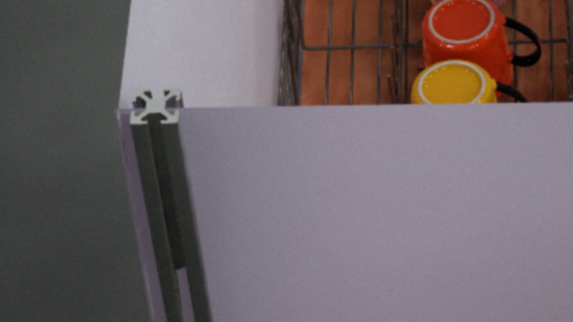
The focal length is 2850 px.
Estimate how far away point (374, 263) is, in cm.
186.6
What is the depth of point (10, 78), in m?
4.140
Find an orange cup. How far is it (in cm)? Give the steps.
Pixel: (444, 25)
Edge pixels: (422, 25), (541, 50)
Apparent span = sqrt((541 - 422)^2 + (50 - 25)^2) = 122 px
Physical span: about 13.1 cm
Depth = focal length * physical span / apparent span = 2850 * 13.1 / 122 = 306.0 cm
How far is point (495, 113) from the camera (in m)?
1.763
